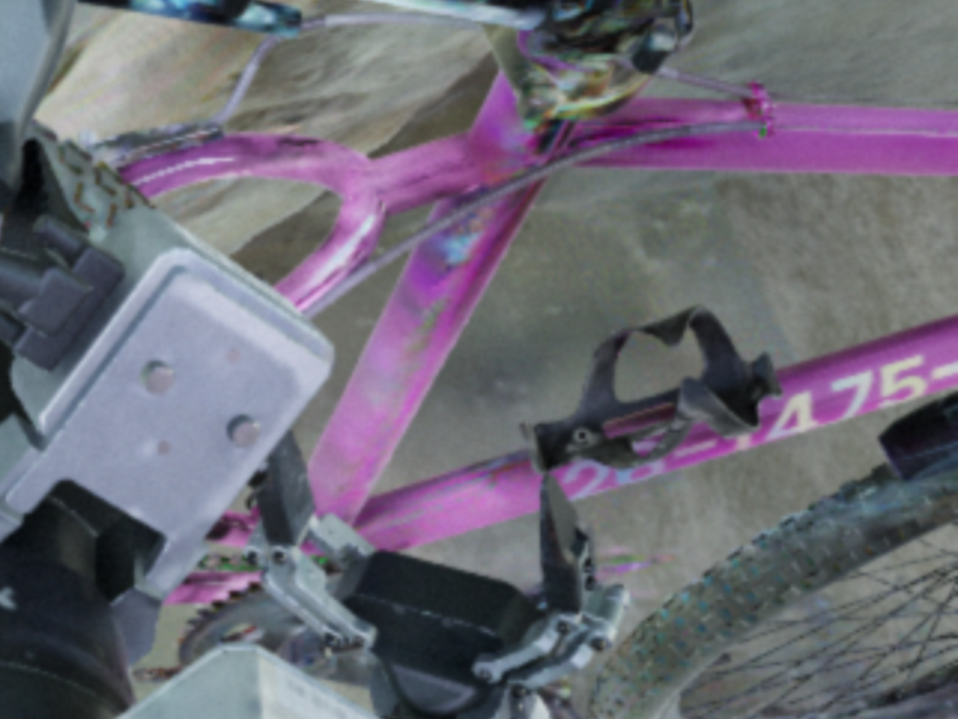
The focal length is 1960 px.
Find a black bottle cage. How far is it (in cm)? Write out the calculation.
Position in the image: (735, 416)
Edges: (522, 433), (769, 354)
Size in pixels = √((769 − 522)² + (433 − 354)²) = 259 px
True size ≈ 14.0 cm
Depth = focal length × true size ÷ size in pixels = 1960 × 14.0 ÷ 259 = 105.9 cm
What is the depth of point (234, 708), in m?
0.25
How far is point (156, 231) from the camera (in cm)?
33.6
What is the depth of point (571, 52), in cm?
73.1
